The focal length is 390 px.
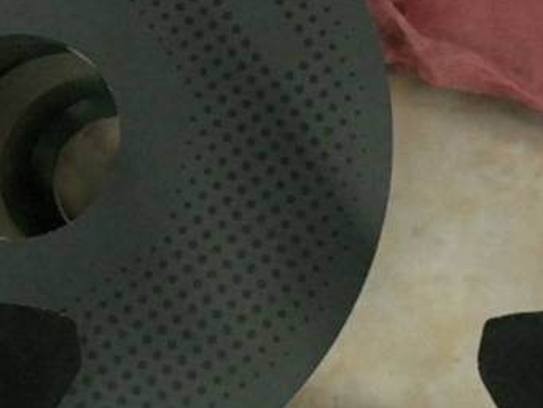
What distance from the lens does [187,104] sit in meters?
0.11

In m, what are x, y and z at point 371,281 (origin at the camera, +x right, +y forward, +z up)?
(0.044, 0.165, -0.035)

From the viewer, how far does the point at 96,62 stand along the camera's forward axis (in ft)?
0.36

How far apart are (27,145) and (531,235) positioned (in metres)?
0.22

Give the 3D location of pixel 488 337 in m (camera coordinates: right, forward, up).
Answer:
(0.045, 0.079, -0.028)

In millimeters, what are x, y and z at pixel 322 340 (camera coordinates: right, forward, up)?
(13, 98, -36)

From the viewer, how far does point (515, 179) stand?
6.66 inches

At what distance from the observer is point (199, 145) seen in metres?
0.11

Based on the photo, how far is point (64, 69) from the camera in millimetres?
148

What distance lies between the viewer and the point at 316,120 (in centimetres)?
10.5

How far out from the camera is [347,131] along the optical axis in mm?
105

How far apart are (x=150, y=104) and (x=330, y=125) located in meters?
0.05

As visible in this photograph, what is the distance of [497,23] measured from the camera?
5.95 inches

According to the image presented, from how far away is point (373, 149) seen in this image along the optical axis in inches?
4.09
